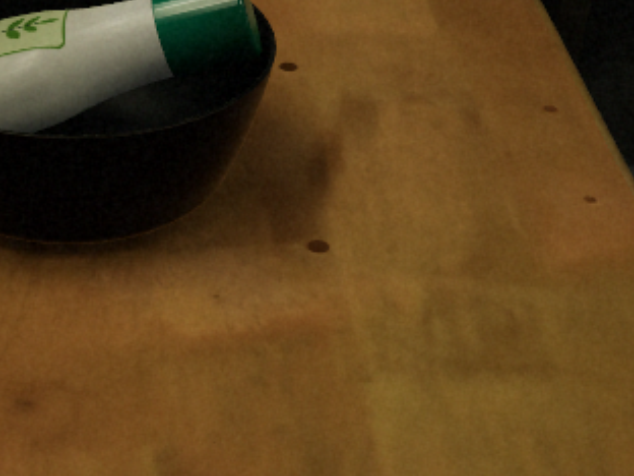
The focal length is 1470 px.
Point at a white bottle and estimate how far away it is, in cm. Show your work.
Pixel: (64, 70)
Edges: (18, 16), (48, 127)
Apparent span = √((48 − 18)² + (127 − 16)²) = 115 px
True span ≈ 5.0 cm
Depth = focal length × true span / apparent span = 1470 × 5.0 / 115 = 63.9 cm
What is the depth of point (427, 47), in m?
0.775
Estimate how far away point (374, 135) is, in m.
0.693
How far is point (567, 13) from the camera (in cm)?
233.0
